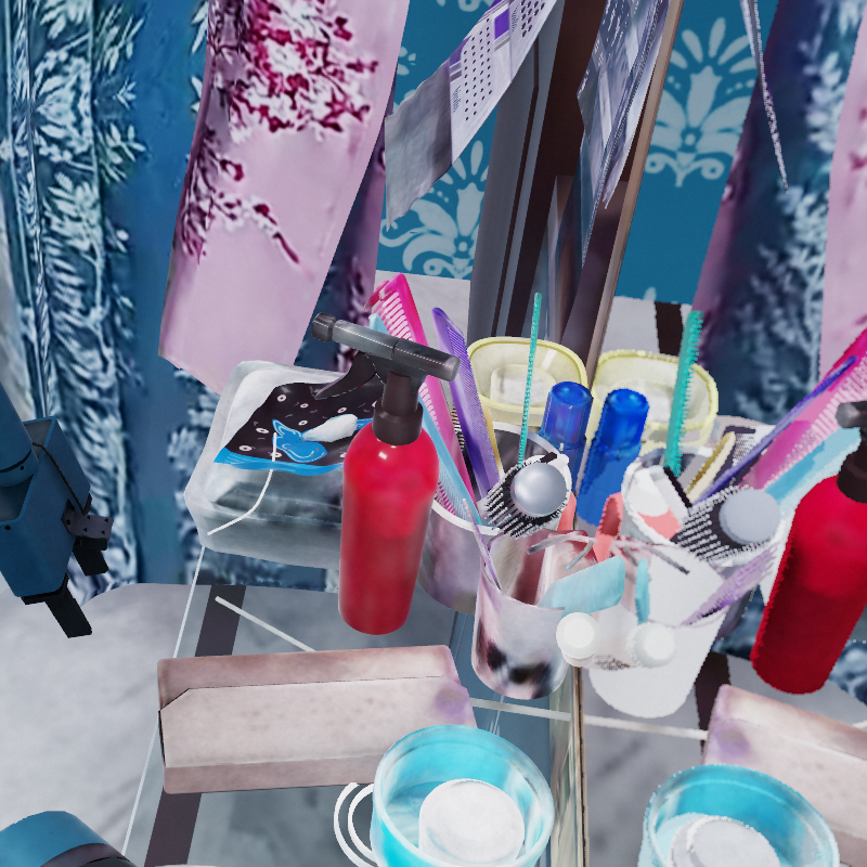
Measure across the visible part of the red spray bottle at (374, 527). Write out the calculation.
Real size ≈ 5.2 cm
Endpoints: (341, 523), (425, 534)
Apparent size = √((425 - 341)² + (534 - 523)²) = 85 px
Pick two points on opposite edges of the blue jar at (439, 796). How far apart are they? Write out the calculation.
Real size ≈ 11.5 cm
Endpoints: (355, 796), (551, 796)
Apparent size = 551 - 355 = 196 px
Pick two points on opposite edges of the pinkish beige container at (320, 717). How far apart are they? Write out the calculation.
Real size ≈ 18.5 cm
Endpoints: (158, 727), (472, 709)
Apparent size = √((472 - 158)² + (727 - 709)²) = 315 px
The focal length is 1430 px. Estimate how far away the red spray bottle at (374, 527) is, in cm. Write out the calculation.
Depth = focal length × real size / apparent size = 1430 × 5.2 / 85 = 87.5 cm
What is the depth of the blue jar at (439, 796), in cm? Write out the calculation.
Depth = focal length × real size / apparent size = 1430 × 11.5 / 196 = 83.9 cm
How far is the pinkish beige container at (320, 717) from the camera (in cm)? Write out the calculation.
Depth = focal length × real size / apparent size = 1430 × 18.5 / 315 = 84.0 cm
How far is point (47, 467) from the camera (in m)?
1.24
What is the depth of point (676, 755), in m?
0.60
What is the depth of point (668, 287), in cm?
75.9
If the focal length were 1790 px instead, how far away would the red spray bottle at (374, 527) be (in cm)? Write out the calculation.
Depth = focal length × real size / apparent size = 1790 × 5.2 / 85 = 109.5 cm
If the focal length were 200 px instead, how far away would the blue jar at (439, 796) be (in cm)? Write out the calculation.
Depth = focal length × real size / apparent size = 200 × 11.5 / 196 = 11.7 cm
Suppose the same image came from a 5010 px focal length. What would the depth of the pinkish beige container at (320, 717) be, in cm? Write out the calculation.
Depth = focal length × real size / apparent size = 5010 × 18.5 / 315 = 294.2 cm
